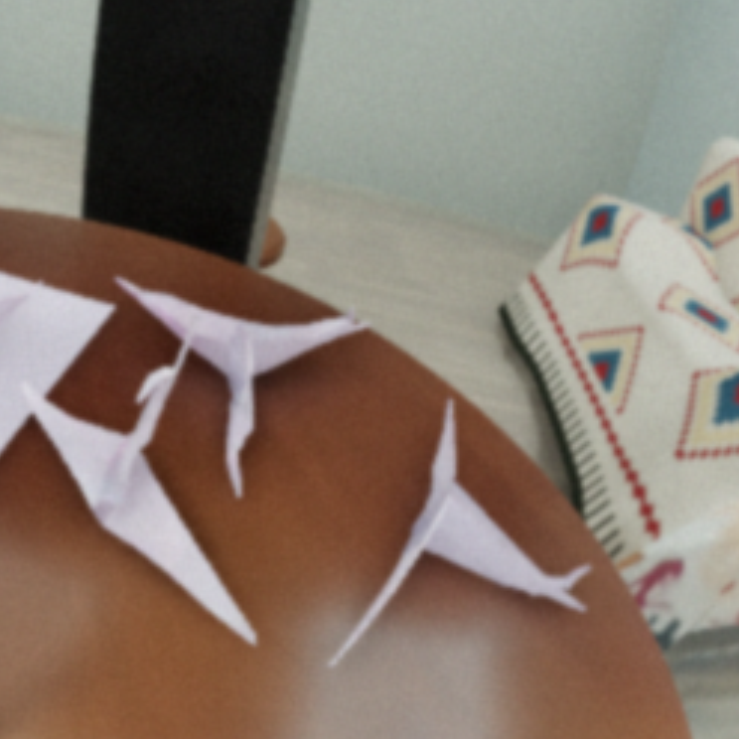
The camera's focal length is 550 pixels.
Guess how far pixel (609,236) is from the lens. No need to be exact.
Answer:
1.35 m
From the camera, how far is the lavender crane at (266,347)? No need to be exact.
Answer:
0.23 m
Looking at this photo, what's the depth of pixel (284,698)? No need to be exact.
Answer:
0.14 m
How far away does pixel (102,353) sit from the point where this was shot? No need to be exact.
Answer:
0.23 m
